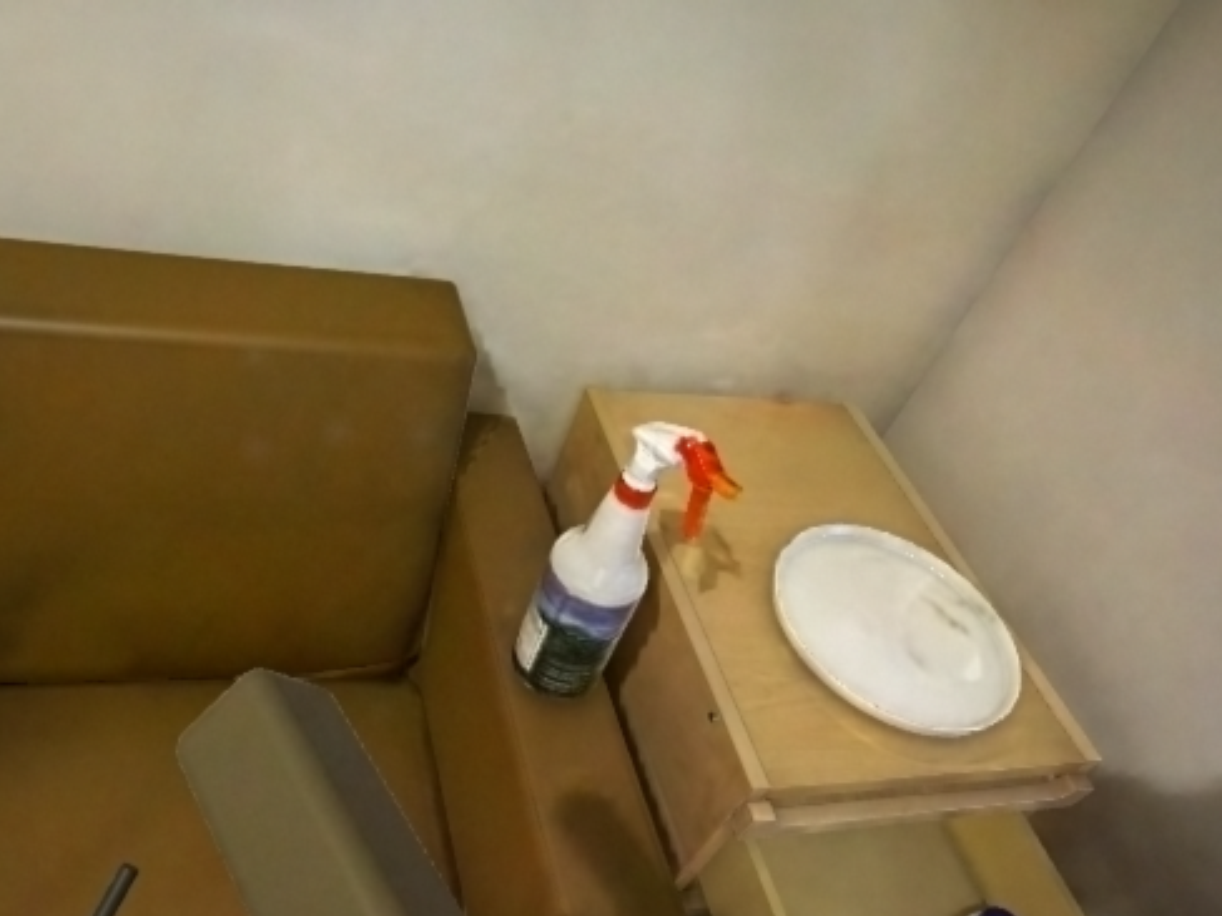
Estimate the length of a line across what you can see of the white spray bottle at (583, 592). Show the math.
True size ~ 8.4 cm
Edge pixels: (542, 573), (632, 615)
Apparent size = sqrt((632 - 542)**2 + (615 - 573)**2) = 99 px
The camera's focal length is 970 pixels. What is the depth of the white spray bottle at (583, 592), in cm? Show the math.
Distance = focal length * true size / apparent size = 970 * 8.4 / 99 = 82.3 cm
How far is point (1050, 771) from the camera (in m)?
0.946
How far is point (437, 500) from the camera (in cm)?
106.5
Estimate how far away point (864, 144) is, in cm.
105.3
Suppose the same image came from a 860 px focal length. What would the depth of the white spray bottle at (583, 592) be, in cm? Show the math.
Distance = focal length * true size / apparent size = 860 * 8.4 / 99 = 73.0 cm
